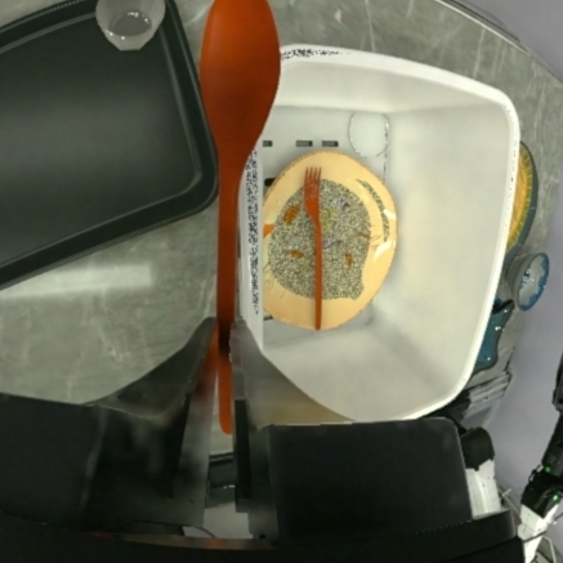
Question: Should the end effector go left or right so it's aligned with the clear drinking glass?
Answer: left

Question: Is the fingertip distance to the black tray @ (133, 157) shorter than 500 millimetres? Answer yes or no.
Answer: Yes

Question: Moving forward 500 millimetres along where it's aimed, does the hand stay short of the clear drinking glass? Answer yes or no.
Answer: No

